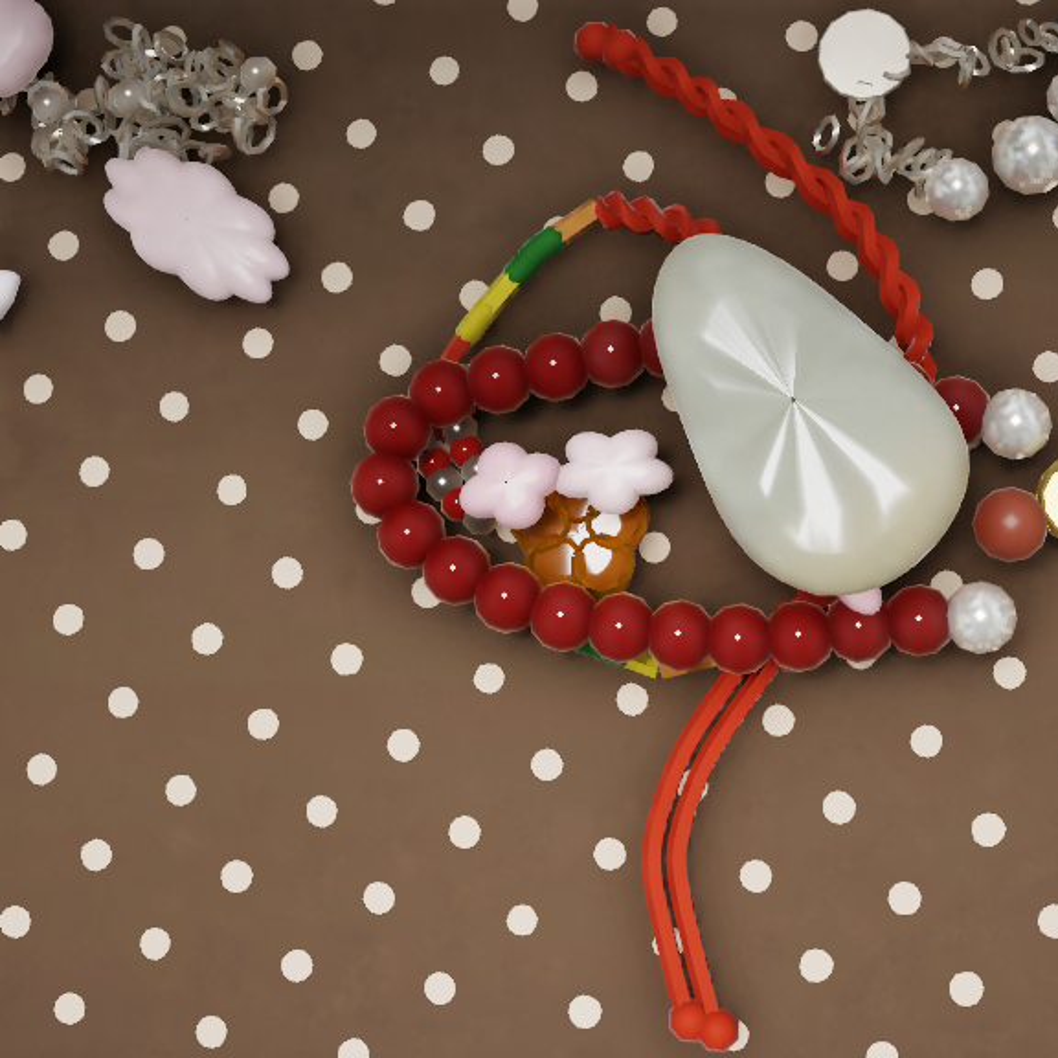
Q1. check: width of the pale green pendant < 5.2 centimetres?
A1. Yes

Q2. How long would the pale green pendant be if I held it up to a ruler?
A2. Around 4.1 centimetres

Q3. In three-dimensional space, how far apart are the pale green pendant seen at (799, 397) and the charm bracelet seen at (162, 215)?
A3. Around 8.1 centimetres

